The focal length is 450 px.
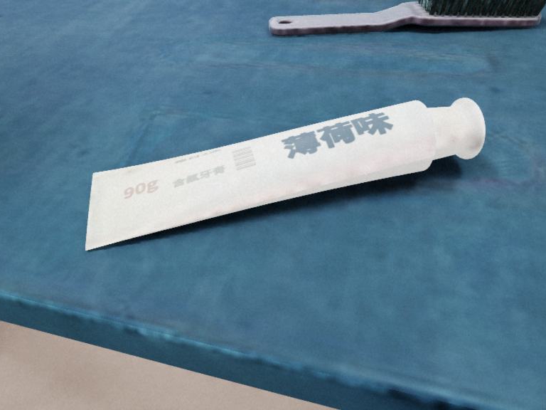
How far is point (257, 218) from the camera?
0.201 m

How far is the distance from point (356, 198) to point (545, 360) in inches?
3.74

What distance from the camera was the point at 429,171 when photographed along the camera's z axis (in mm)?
226

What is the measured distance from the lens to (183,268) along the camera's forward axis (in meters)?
0.180

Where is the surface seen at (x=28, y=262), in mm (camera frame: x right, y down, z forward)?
(-100, 23, 182)

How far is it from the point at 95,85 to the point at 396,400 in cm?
25.6

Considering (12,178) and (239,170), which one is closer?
(239,170)

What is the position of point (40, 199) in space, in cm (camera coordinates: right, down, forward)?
(-11.0, -0.3, 21.0)

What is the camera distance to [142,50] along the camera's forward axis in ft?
1.100

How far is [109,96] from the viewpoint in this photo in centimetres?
28.4

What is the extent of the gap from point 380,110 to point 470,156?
0.160 ft

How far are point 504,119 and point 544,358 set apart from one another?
0.500 feet

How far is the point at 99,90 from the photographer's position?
0.951 ft

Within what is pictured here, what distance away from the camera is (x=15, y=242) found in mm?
190

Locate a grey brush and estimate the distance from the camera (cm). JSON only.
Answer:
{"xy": [335, 22], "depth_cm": 35.5}

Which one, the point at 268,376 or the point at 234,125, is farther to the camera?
the point at 234,125

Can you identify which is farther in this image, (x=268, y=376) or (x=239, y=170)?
(x=239, y=170)

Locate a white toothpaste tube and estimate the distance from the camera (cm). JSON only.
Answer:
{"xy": [202, 175], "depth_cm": 20.2}

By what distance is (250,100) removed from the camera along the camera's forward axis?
27.9 centimetres
